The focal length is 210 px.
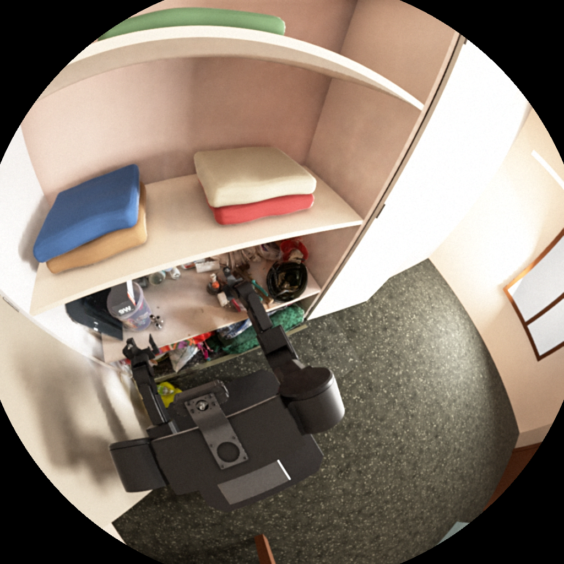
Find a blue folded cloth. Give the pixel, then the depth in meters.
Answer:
[98,208], 0.362 meters

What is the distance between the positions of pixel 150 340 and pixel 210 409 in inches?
21.83

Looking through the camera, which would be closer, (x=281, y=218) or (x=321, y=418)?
(x=321, y=418)

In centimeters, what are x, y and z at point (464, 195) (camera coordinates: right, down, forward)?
(143.8, -68.5, 112.2)

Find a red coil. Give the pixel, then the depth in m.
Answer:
(300, 246), 1.043 m

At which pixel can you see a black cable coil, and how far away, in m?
(275, 284), 1.025 m

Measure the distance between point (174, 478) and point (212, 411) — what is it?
16.3 centimetres

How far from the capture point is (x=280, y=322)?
1226mm

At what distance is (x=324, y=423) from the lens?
341 mm

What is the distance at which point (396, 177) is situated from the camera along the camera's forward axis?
571mm

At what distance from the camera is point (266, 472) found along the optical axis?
1.090 ft

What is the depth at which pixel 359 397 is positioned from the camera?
3.855ft

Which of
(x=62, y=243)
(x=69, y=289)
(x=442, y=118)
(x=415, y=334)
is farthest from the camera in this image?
(x=415, y=334)

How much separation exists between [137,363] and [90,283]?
0.36m

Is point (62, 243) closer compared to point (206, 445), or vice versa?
point (206, 445)

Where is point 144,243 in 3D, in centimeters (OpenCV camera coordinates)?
(-37.0, -10.4, 47.7)

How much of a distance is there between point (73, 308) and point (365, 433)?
5.472ft

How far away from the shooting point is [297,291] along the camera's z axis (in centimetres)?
103.6

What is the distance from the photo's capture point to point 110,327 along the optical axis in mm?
687

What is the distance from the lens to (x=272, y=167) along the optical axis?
0.59m
